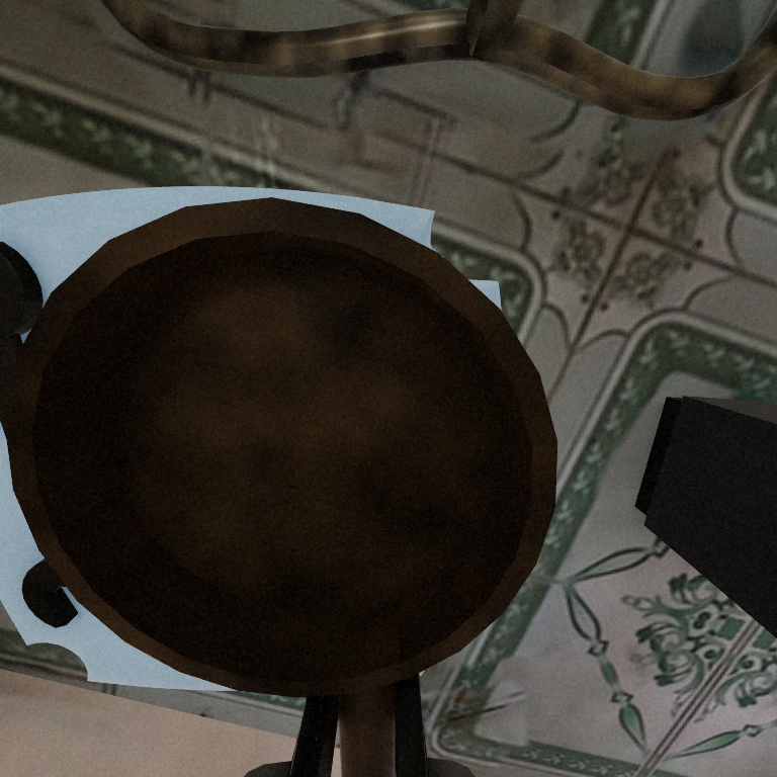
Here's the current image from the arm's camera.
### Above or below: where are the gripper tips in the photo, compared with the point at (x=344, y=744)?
above

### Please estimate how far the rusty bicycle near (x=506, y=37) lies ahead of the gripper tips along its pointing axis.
12.5 centimetres

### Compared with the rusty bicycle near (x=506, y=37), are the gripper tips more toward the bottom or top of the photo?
bottom

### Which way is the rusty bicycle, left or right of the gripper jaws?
right

